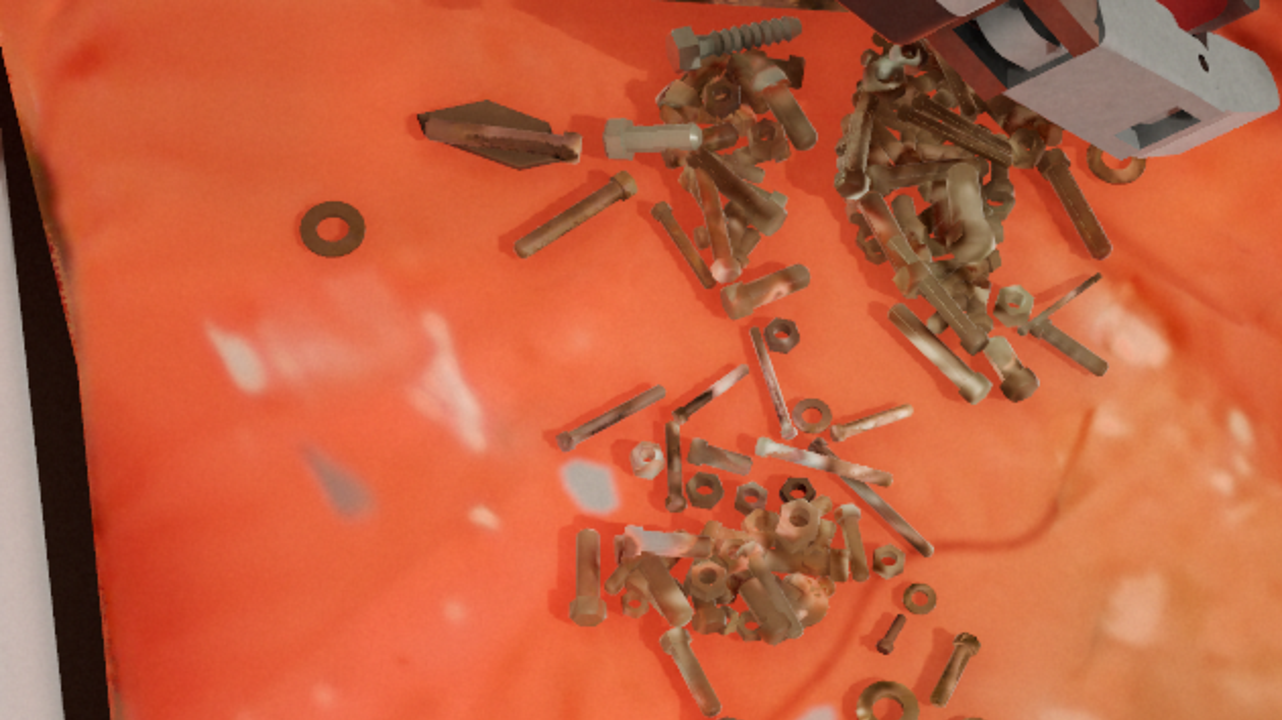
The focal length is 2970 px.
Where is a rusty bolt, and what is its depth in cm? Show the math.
Pixel: (963, 180)
Edges: (969, 165), (969, 262)
Size in pixels = 262 - 165 = 97 px
True size: about 3.1 cm
Depth = focal length * true size / size in pixels = 2970 * 3.1 / 97 = 94.9 cm
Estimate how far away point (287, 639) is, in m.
0.843
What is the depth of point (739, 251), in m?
0.903
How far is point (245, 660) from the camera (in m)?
0.839
